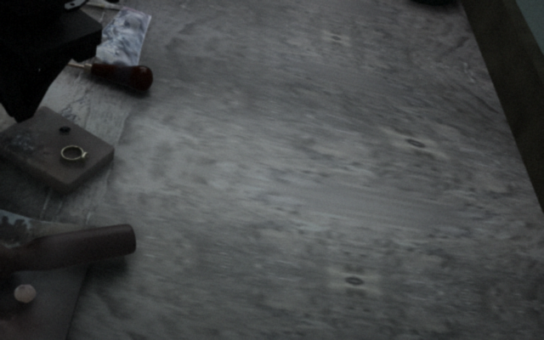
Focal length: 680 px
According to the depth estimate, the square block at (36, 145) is 54.2 cm from the camera.
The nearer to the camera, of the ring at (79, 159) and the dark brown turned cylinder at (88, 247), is the dark brown turned cylinder.
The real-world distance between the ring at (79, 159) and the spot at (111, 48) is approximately 18.2 cm.
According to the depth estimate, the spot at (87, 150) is 55.1 cm from the camera.
